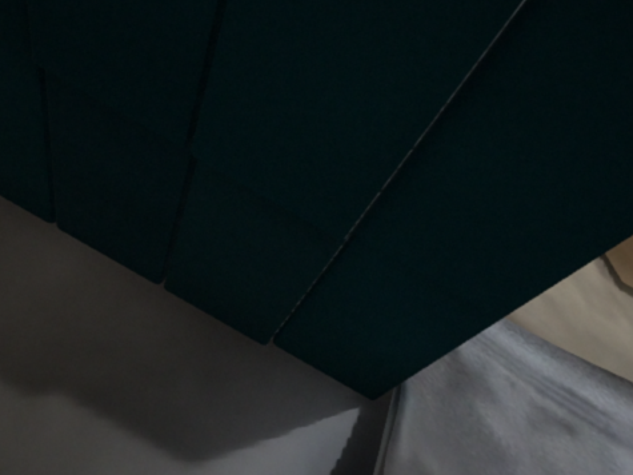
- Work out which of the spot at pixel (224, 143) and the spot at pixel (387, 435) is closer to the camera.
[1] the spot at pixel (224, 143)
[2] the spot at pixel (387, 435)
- 1
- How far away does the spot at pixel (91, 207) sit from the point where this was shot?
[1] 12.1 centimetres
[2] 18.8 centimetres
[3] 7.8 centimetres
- 1
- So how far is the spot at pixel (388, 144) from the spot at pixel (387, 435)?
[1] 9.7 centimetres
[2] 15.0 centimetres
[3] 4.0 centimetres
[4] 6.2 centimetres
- 1
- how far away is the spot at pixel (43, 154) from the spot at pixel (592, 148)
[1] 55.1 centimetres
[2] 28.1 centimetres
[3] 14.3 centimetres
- 3
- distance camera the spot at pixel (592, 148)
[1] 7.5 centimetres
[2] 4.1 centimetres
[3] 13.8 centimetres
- 1
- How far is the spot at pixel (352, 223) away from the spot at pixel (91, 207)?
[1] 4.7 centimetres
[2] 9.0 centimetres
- 2
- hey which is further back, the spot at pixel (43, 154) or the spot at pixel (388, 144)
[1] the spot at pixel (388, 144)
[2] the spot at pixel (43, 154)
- 2
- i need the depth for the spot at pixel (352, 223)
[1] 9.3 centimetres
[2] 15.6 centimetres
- 1
